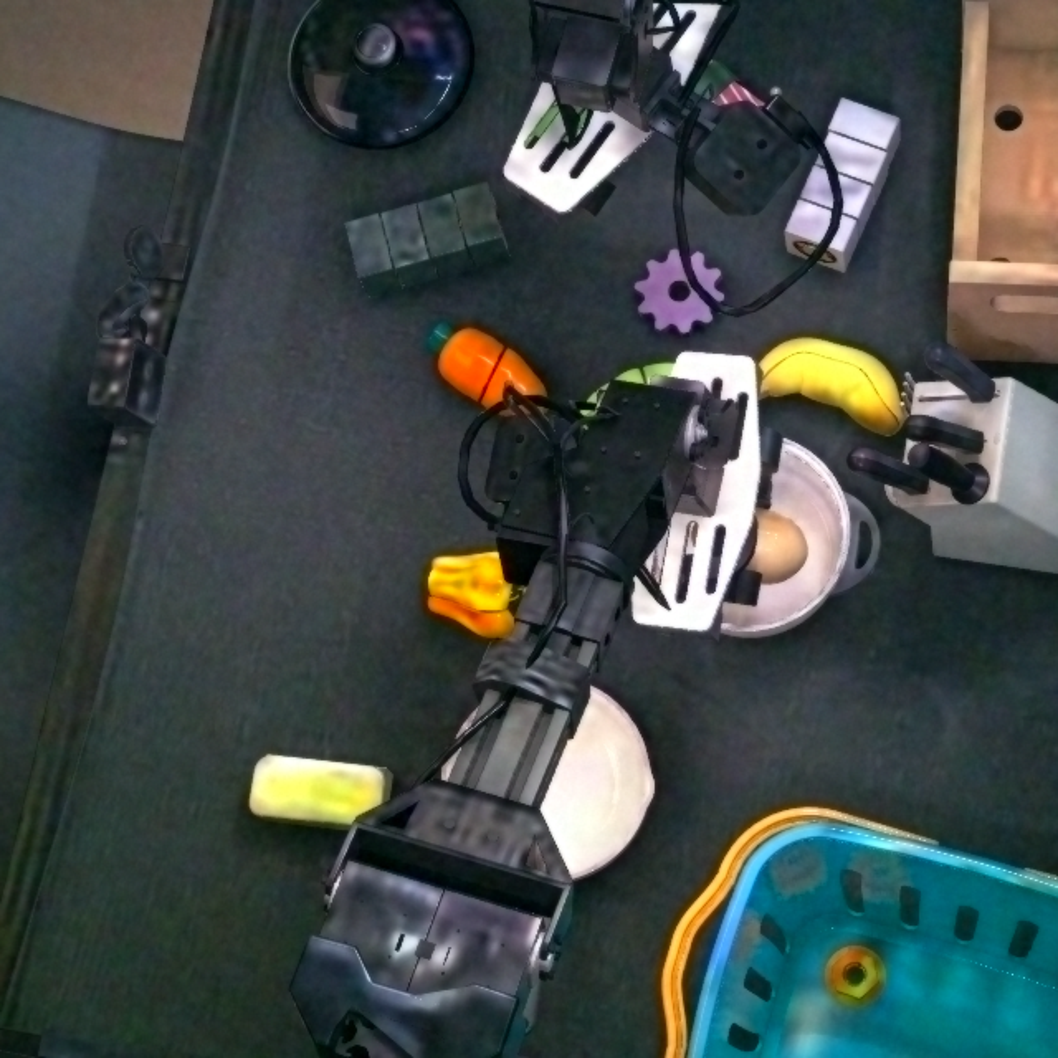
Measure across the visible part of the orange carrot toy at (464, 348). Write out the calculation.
Real size: about 3.5 cm
Opposite edges: (448, 381), (474, 329)
Size in the image = sqrt((474 - 448)^2 + (381 - 329)^2) = 58 px
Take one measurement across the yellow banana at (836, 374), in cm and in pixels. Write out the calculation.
Real size: about 3.5 cm
Opposite edges: (828, 404), (845, 345)
Size in the image = sqrt((845 - 828)^2 + (404 - 345)^2) = 61 px
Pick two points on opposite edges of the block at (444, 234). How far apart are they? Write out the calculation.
Real size: about 4.9 cm
Opposite edges: (434, 198), (456, 273)
Size in the image = sqrt((456 - 434)^2 + (273 - 198)^2) = 78 px
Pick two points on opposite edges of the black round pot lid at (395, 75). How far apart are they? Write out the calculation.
Real size: about 11.6 cm
Opposite edges: (287, 75), (472, 75)
Size in the image = 472 - 287 = 185 px
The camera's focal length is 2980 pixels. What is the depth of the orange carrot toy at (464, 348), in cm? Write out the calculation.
Depth = focal length * real size / size in the image = 2980 * 3.5 / 58 = 179.8 cm
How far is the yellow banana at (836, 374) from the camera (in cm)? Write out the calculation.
Depth = focal length * real size / size in the image = 2980 * 3.5 / 61 = 171.0 cm
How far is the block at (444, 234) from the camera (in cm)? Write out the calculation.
Depth = focal length * real size / size in the image = 2980 * 4.9 / 78 = 187.2 cm
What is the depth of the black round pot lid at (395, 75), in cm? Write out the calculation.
Depth = focal length * real size / size in the image = 2980 * 11.6 / 185 = 186.9 cm
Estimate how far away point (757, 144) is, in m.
1.53
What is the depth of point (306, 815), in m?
1.71
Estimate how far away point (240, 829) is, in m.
1.75
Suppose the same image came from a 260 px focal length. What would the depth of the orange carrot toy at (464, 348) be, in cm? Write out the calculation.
Depth = focal length * real size / size in the image = 260 * 3.5 / 58 = 15.7 cm
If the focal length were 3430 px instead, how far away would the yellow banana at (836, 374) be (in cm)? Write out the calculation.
Depth = focal length * real size / size in the image = 3430 * 3.5 / 61 = 196.8 cm
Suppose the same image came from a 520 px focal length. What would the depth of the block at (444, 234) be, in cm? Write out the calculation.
Depth = focal length * real size / size in the image = 520 * 4.9 / 78 = 32.7 cm
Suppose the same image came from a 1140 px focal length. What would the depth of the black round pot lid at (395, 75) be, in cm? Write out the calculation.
Depth = focal length * real size / size in the image = 1140 * 11.6 / 185 = 71.5 cm
